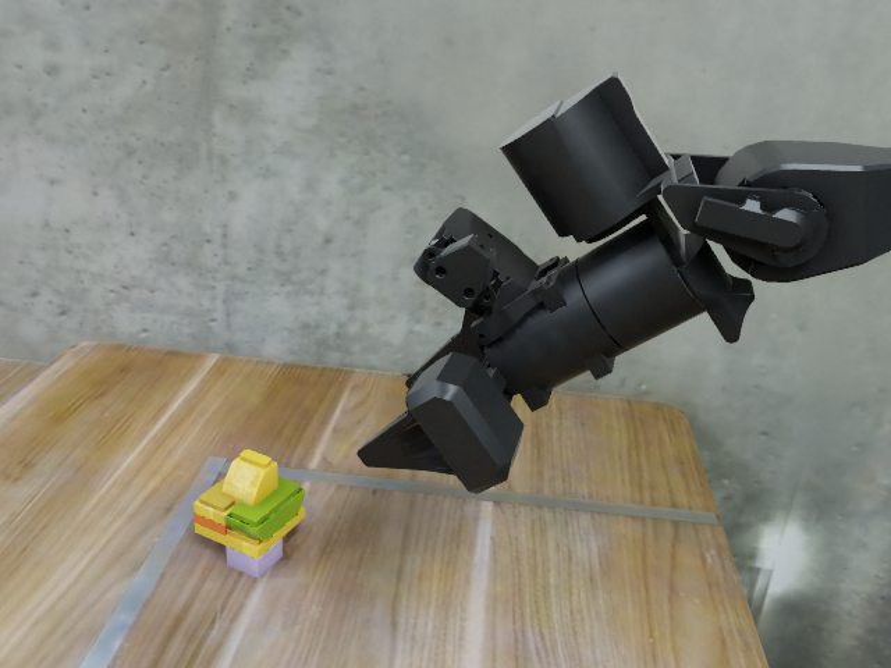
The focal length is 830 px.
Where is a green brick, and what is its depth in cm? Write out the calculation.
Pixel: (272, 514)
Opposite edges: (242, 531), (297, 482)
Apparent size = √((297 - 242)² + (531 - 482)²) = 74 px
Real size ≈ 6.2 cm
Distance = focal length · real size / apparent size = 830 · 6.2 / 74 = 69.5 cm
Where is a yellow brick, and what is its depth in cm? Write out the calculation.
Pixel: (256, 476)
Opposite edges: (243, 502), (262, 455)
Apparent size = √((262 - 243)² + (502 - 455)²) = 51 px
Real size ≈ 4.0 cm
Distance = focal length · real size / apparent size = 830 · 4.0 / 51 = 65.1 cm
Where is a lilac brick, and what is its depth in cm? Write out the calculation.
Pixel: (265, 564)
Opposite edges: (228, 565), (281, 556)
Apparent size = √((281 - 228)² + (565 - 556)²) = 54 px
Real size ≈ 4.2 cm
Distance = focal length · real size / apparent size = 830 · 4.2 / 54 = 64.6 cm
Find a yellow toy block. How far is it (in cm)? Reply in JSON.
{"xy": [222, 507], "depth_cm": 65.8}
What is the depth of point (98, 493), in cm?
74.9
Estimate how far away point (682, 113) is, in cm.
85.9
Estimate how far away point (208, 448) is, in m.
0.827
